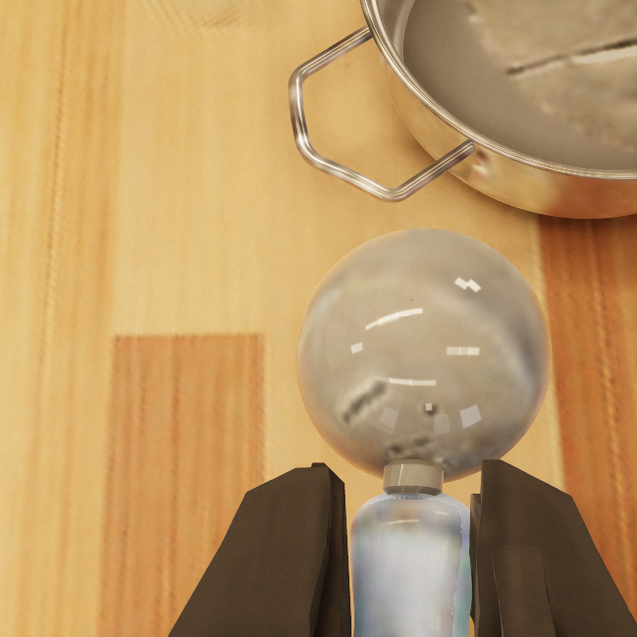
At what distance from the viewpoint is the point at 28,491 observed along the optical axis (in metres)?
0.216

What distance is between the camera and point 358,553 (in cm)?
14.2

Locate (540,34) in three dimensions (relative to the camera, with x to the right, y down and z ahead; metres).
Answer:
(0.052, -0.066, 0.256)

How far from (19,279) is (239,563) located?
0.129 m

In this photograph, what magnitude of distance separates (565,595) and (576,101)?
16.0cm

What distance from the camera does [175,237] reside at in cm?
23.7

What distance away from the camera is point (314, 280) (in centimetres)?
23.3

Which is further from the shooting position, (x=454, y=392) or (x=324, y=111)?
(x=324, y=111)

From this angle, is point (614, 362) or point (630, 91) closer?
point (614, 362)

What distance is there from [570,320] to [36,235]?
0.113m

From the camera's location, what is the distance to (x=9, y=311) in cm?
23.1

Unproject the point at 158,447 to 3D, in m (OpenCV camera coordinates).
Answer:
(-0.031, 0.025, 0.219)

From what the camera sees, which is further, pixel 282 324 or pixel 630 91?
pixel 630 91

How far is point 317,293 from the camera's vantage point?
151 millimetres

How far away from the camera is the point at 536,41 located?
0.255 m

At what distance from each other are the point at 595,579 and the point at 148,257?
0.143 m

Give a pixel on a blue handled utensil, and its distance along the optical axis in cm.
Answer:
(450, 334), 13.8 cm

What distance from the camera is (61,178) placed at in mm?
243
